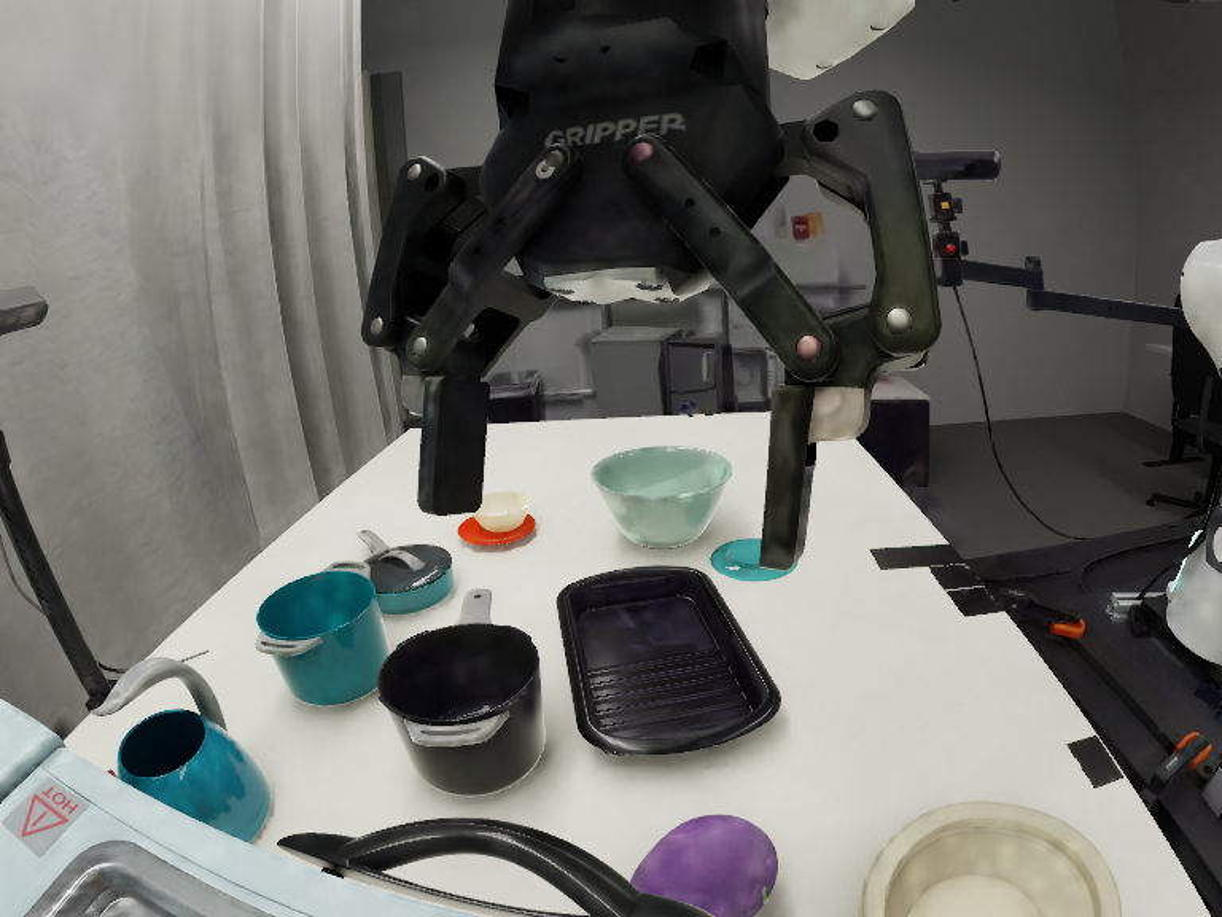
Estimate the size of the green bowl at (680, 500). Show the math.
Physical size: about 13.5 cm
Opposite edges: (601, 497), (720, 497)
Apparent size = 720 - 601 = 119 px
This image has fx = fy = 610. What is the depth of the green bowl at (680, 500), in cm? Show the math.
Depth = focal length * physical size / apparent size = 610 * 13.5 / 119 = 69.2 cm
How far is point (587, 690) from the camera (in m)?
0.443
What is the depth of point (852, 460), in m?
0.941
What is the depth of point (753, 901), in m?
0.248
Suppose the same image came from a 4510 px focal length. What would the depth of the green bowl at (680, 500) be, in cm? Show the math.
Depth = focal length * physical size / apparent size = 4510 * 13.5 / 119 = 511.6 cm
